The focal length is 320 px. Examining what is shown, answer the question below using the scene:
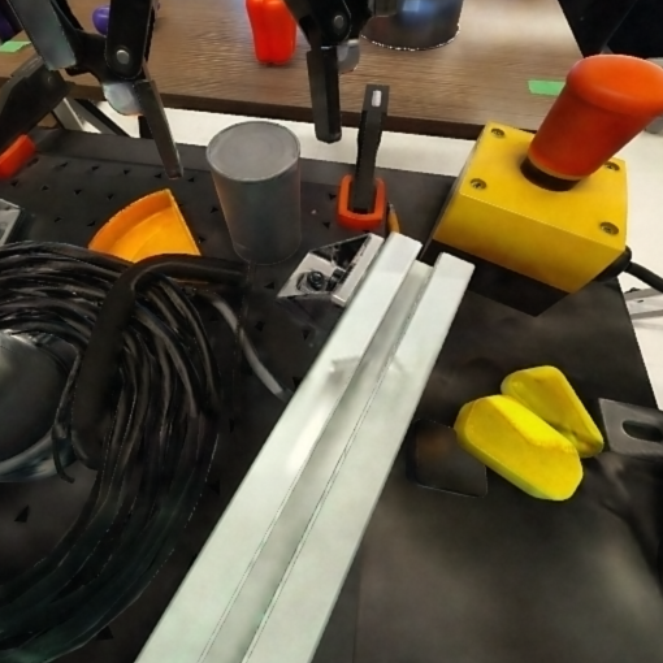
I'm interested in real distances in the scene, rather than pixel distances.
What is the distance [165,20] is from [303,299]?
44.5cm

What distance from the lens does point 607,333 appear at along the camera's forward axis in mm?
203

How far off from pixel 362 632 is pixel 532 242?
0.18m

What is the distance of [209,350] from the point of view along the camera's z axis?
125 mm

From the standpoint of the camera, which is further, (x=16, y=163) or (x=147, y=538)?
(x=16, y=163)

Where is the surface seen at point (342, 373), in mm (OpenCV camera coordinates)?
(2, 13, 123)

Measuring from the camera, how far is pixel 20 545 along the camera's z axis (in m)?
0.12

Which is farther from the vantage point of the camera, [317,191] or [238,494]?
[317,191]

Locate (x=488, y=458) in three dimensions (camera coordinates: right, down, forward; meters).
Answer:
(0.063, 0.050, 0.156)

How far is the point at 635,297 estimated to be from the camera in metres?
0.94

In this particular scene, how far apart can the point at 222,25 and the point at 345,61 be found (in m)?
0.34

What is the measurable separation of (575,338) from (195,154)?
28.2 cm

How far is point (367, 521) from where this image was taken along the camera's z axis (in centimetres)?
10.7

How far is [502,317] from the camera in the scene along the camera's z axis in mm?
200

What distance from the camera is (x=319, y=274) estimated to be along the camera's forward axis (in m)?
0.17

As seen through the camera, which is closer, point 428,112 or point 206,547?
point 206,547

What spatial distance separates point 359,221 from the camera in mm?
192
